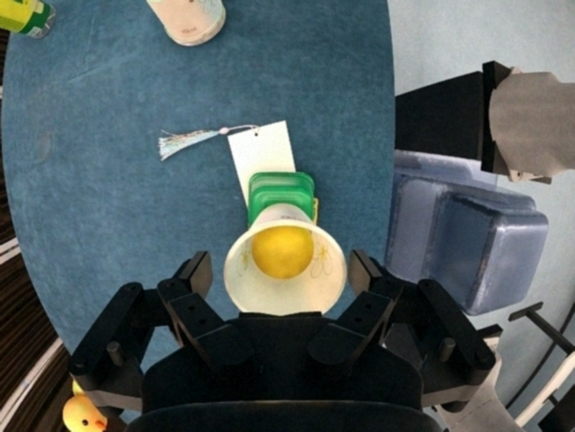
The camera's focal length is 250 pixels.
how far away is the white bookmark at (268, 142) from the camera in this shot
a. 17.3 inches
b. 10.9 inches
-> b. 10.9 inches
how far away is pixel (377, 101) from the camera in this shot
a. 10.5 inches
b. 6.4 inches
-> a. 10.5 inches
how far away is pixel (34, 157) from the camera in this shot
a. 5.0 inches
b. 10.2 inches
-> b. 10.2 inches
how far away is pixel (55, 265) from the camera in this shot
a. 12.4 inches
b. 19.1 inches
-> a. 12.4 inches
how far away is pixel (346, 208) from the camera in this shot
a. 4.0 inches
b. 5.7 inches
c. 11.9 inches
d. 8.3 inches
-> c. 11.9 inches
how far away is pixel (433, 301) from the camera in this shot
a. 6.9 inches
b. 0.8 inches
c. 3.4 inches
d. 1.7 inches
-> c. 3.4 inches
